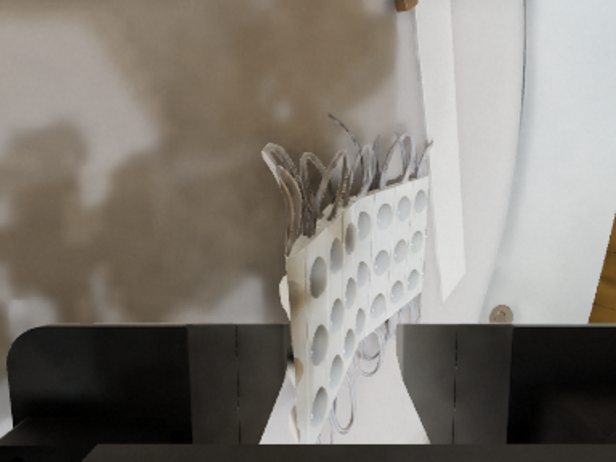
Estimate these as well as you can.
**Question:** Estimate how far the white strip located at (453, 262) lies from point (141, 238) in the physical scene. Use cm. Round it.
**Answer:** 23 cm

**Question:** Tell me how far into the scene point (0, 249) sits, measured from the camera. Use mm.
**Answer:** 99 mm

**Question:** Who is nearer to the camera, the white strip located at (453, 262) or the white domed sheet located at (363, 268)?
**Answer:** The white domed sheet

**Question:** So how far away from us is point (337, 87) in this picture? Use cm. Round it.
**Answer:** 17 cm

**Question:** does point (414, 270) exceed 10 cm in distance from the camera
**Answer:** Yep

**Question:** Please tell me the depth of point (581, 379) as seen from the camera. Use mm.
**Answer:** 59 mm

